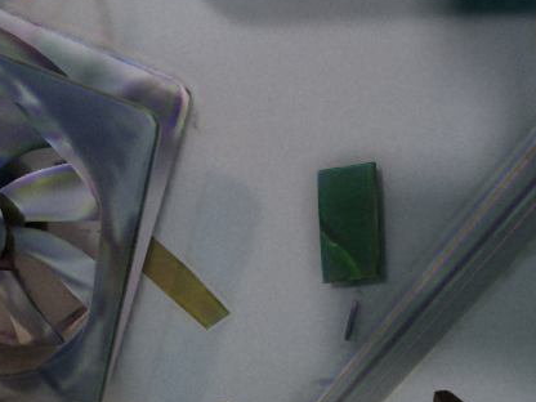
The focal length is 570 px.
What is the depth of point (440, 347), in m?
0.233
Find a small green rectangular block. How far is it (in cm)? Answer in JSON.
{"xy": [351, 182], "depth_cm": 19.9}
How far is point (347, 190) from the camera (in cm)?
20.0
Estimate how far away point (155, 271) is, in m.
0.214
